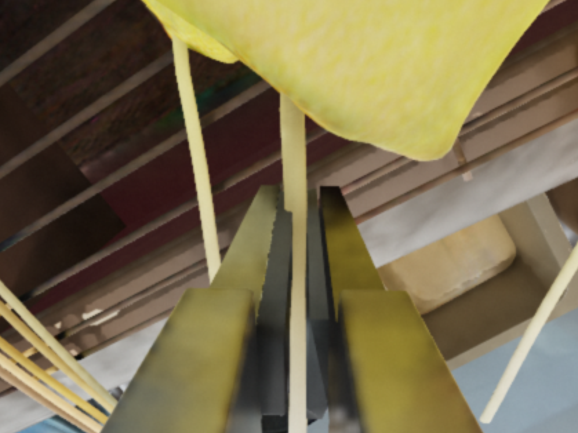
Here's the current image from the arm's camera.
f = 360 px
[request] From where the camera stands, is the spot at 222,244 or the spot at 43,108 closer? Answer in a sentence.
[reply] Looking at the spot at 222,244 and the spot at 43,108, what sits nearer the lens is the spot at 222,244.
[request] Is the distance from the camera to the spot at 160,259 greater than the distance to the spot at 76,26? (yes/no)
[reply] yes
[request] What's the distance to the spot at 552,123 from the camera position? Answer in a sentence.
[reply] Looking through the camera, the spot at 552,123 is about 11.5 centimeters away.
